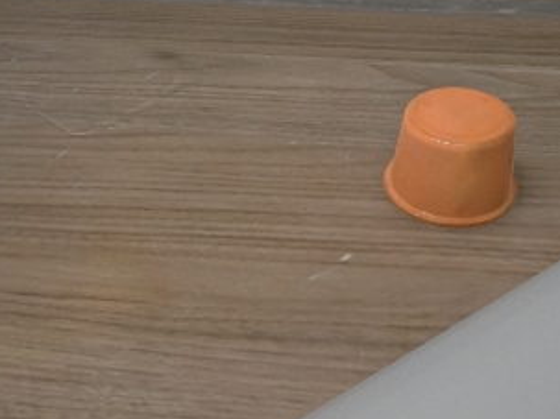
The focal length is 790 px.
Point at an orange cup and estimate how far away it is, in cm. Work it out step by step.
Position in the image: (462, 189)
Edges: (450, 87), (450, 227)
Apparent size = 227 - 87 = 140 px
Actual size ≈ 6.4 cm
Distance from the camera = focal length × actual size / apparent size = 790 × 6.4 / 140 = 36.1 cm
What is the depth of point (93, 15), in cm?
49.6
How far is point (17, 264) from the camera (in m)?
0.33
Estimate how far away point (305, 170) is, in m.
0.38
